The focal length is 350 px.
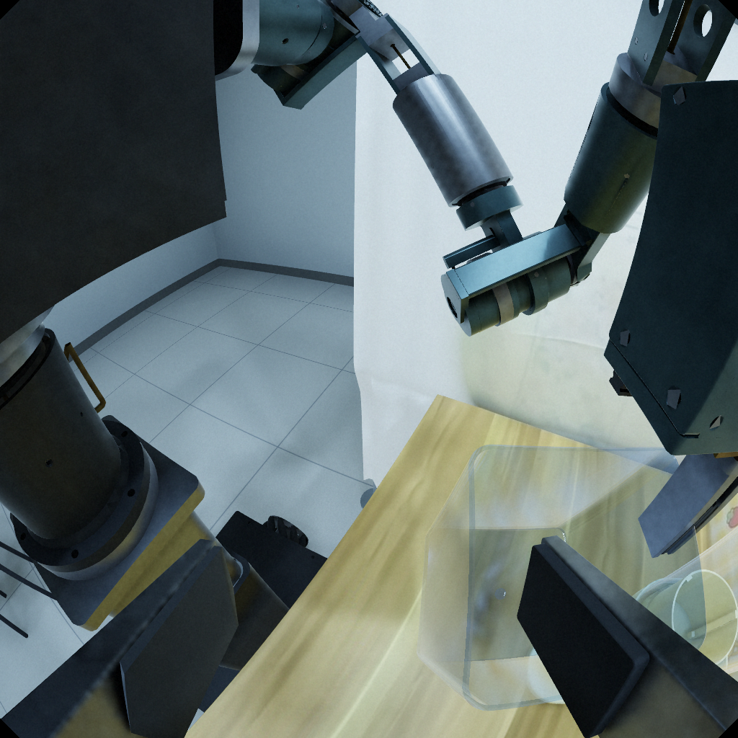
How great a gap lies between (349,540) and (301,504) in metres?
0.910

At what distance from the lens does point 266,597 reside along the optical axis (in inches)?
14.57

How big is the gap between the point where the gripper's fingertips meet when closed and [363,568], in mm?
382

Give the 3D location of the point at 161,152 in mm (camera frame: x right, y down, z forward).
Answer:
(-100, -104, 125)

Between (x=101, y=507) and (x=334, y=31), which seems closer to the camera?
(x=101, y=507)

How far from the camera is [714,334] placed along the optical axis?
0.045m

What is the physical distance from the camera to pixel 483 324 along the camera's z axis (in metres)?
0.277

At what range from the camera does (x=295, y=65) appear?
0.275 m

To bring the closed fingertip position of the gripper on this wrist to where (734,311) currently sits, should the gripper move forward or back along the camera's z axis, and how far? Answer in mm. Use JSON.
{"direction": "back", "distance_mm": 27}

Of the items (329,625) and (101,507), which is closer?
(101,507)

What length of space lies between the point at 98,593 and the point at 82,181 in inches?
9.25

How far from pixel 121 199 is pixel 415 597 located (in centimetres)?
45.9

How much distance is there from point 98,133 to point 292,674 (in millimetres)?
478

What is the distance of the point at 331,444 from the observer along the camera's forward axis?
1.493m

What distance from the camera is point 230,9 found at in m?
0.117

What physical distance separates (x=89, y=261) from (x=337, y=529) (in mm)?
1231

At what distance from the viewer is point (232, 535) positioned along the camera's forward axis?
0.871 meters

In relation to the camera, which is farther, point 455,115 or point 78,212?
point 455,115

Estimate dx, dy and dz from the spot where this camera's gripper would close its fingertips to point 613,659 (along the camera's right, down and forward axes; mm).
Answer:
(34, -7, -36)

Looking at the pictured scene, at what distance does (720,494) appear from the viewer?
80mm

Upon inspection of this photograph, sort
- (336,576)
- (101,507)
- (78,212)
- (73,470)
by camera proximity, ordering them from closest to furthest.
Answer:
(78,212) < (73,470) < (101,507) < (336,576)

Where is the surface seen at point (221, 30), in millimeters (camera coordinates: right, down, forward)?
(-90, -208, 129)

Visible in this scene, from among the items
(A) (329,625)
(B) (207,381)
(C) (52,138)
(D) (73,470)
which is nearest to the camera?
(C) (52,138)

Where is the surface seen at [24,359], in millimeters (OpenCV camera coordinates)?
(-173, -5, 115)

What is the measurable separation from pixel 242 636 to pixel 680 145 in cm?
53.3

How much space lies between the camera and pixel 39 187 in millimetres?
78

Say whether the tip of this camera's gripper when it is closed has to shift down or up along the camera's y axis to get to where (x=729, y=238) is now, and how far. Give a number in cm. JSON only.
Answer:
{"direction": "up", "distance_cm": 7.6}
